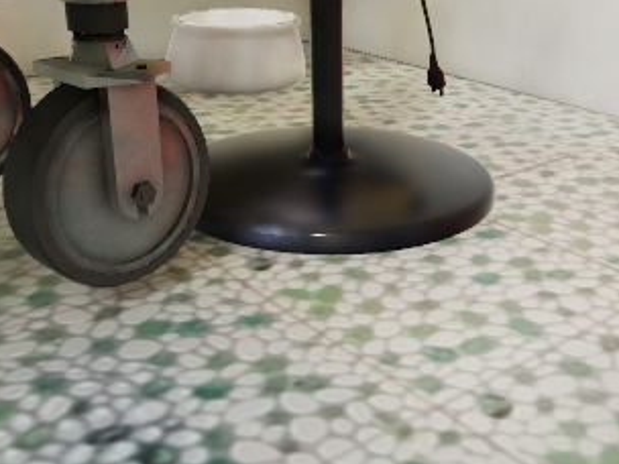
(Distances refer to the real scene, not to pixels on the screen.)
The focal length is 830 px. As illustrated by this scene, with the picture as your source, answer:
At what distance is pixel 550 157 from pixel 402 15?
63.5 centimetres

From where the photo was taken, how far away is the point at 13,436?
1.859 feet

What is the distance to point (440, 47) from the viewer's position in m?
1.577

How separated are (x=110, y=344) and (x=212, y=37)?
85.4 cm

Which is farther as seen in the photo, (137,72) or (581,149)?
(581,149)

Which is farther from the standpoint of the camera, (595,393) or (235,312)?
(235,312)

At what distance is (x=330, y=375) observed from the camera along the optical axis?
2.073 feet

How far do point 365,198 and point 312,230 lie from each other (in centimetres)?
9.0

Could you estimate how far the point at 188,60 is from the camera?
143.4cm

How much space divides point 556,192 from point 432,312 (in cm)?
35.4

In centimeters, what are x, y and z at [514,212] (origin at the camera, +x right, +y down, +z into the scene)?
(23.3, -2.2, 93.5)

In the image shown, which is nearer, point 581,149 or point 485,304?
point 485,304

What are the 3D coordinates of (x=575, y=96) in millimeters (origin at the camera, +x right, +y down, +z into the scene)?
(441, -225, 1358)

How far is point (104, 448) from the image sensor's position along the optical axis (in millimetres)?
554

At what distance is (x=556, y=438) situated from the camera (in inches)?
21.97

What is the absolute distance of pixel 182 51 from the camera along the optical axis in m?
1.445

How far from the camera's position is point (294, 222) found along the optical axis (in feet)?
2.773

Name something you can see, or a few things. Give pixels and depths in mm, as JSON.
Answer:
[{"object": "white basin", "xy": [239, 41], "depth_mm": 1414}, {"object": "black cable", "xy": [438, 82], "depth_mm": 988}]
